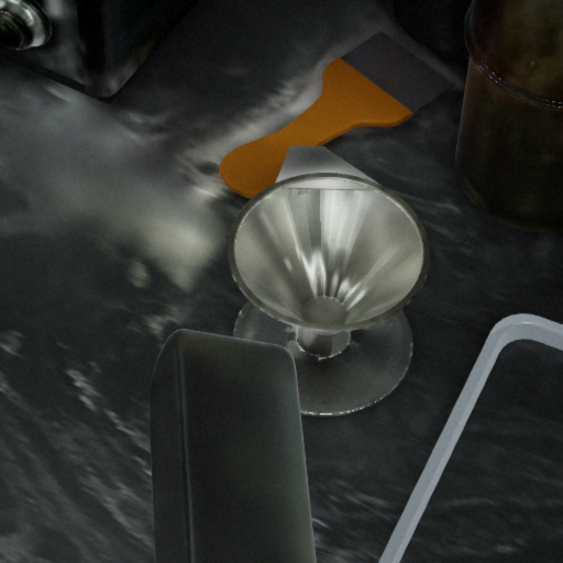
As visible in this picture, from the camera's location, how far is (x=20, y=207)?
1.041 m

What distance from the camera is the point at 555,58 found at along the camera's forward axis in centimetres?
92.1

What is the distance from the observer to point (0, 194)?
41.20 inches

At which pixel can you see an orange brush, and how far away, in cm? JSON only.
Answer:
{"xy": [351, 88], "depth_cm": 109.7}

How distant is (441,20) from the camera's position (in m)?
1.100

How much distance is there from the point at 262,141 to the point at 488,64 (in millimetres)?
171

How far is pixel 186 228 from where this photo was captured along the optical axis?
103.3 cm

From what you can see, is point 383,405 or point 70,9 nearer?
point 383,405

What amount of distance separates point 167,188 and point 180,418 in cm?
65.6

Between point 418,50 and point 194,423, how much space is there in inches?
29.81

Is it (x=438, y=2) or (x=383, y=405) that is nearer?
(x=383, y=405)

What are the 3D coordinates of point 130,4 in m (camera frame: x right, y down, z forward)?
(-0.090, -0.165, 1.051)

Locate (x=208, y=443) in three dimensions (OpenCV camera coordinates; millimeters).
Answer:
(-17, 37, 399)

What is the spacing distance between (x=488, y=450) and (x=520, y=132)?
17.7cm

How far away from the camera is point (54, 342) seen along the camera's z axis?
3.217 ft

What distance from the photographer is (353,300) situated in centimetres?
95.9

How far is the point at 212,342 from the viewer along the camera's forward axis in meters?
0.419
